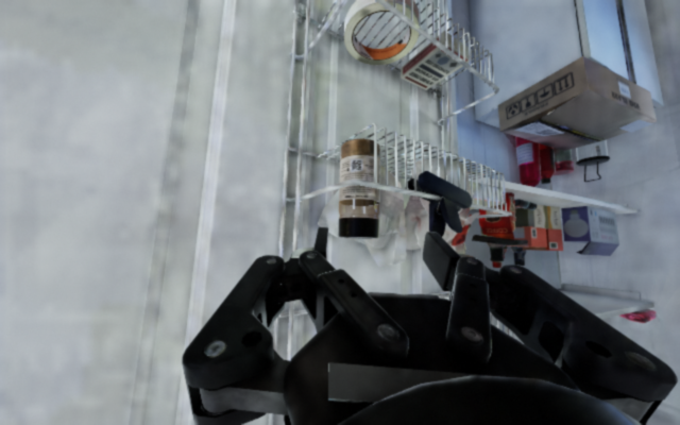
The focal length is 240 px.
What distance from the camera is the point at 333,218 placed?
0.991 feet

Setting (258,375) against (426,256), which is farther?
(426,256)

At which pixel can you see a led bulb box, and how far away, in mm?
(582, 226), 885 mm

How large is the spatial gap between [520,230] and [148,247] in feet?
3.560

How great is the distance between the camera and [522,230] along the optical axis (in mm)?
883

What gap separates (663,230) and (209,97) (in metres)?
1.640

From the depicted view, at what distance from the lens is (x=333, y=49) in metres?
0.363

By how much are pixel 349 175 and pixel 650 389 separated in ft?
0.694

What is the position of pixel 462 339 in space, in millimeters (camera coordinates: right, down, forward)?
(36, 38, 70)

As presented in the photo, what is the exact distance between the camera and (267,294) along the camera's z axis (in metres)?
0.114

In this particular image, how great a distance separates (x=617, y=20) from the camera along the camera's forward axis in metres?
0.876

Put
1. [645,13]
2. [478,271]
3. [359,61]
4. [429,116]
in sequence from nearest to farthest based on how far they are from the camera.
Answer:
[478,271] < [359,61] < [429,116] < [645,13]

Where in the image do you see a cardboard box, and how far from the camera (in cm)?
(598,111), 80.3 cm

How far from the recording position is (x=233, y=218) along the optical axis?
0.255m

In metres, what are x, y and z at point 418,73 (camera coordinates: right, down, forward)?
(0.130, -0.231, 0.395)

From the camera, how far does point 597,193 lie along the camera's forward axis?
1.154m

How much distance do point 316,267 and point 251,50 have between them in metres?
0.298

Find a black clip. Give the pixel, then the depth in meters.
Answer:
(439,217), 0.265 meters

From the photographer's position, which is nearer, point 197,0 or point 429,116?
point 197,0

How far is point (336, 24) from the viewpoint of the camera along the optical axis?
37.0 cm
